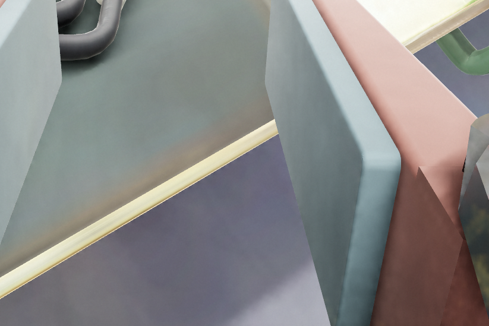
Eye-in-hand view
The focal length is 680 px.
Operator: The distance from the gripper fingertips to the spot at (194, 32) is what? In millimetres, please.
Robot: 58 mm
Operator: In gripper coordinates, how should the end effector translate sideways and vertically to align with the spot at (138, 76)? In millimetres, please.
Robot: 7 mm left, then 25 mm down
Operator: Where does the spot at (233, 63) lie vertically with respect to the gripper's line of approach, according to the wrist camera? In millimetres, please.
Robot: 26 mm down
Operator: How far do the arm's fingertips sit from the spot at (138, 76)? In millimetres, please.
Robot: 48 mm
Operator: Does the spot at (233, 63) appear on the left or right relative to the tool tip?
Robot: Right
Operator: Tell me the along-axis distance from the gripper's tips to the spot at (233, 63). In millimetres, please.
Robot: 51 mm
